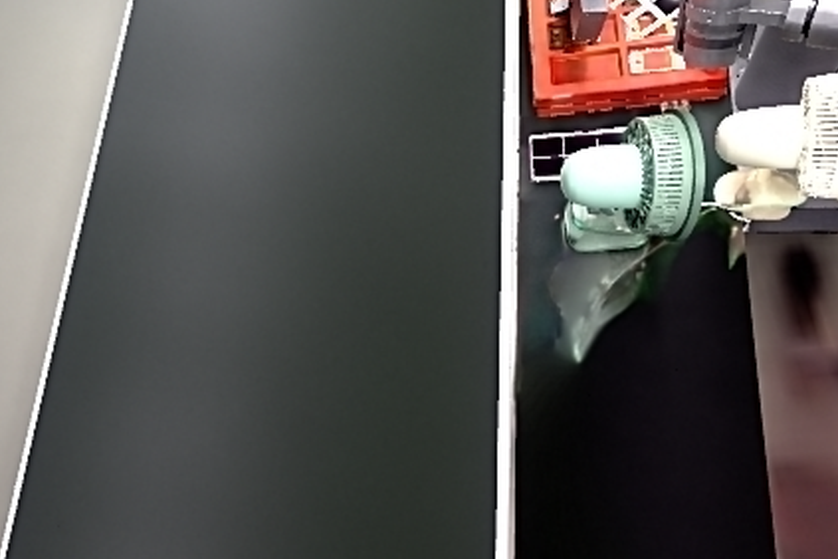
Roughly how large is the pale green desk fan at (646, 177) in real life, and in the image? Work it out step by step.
Physical size ≈ 19.2 cm
Edge pixels: (563, 188), (705, 170)
Apparent size = √((705 - 563)² + (188 - 170)²) = 143 px
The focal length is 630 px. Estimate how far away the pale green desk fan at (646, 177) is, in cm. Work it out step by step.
Depth = focal length · physical size / apparent size = 630 · 19.2 / 143 = 84.6 cm
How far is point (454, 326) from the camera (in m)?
0.646
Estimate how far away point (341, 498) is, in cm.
62.1
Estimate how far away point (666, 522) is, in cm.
96.8
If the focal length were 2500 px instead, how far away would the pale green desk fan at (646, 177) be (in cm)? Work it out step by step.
Depth = focal length · physical size / apparent size = 2500 · 19.2 / 143 = 335.7 cm
